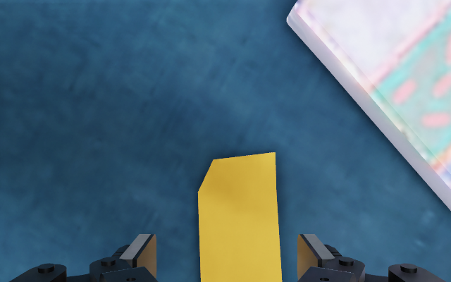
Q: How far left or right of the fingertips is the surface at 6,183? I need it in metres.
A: Left 0.136 metres.
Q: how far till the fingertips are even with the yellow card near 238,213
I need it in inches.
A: 2.7 inches.
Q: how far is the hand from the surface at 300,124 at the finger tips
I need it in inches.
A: 4.1 inches.
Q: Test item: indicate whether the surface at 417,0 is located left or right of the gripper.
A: Right.
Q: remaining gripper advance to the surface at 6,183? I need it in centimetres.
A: 7.1 centimetres.
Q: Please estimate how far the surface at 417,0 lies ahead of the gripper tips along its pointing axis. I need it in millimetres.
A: 39 millimetres.
